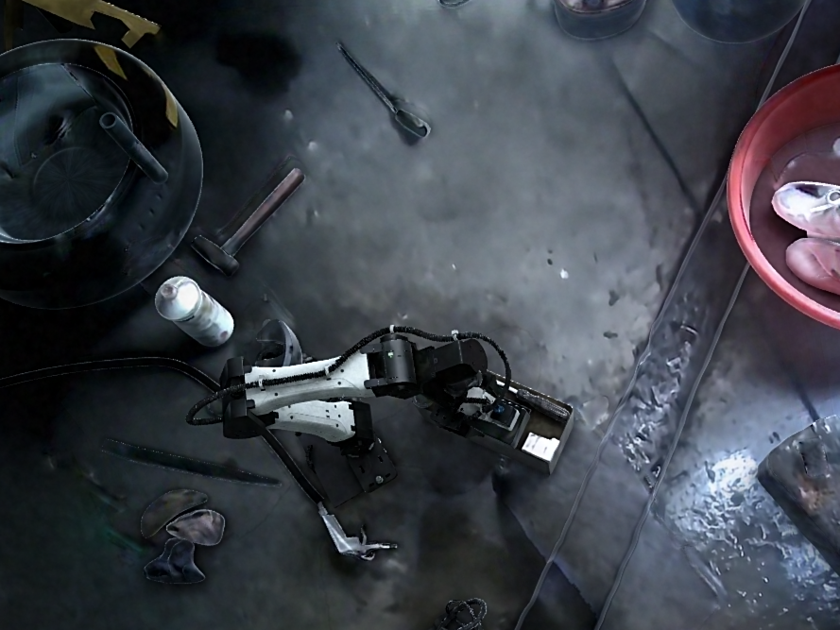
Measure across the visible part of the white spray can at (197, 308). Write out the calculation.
Real size ~ 8.2 cm
Edges: (180, 328), (209, 295)
Size in the image = sqrt((209 - 180)**2 + (328 - 295)**2) = 44 px
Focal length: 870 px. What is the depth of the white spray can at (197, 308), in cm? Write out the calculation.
Distance = focal length * real size / size in the image = 870 * 8.2 / 44 = 162.1 cm
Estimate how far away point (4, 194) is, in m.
1.85
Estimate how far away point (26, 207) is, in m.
1.84
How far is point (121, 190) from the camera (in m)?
1.69
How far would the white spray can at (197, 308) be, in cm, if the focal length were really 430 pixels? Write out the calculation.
Distance = focal length * real size / size in the image = 430 * 8.2 / 44 = 80.1 cm
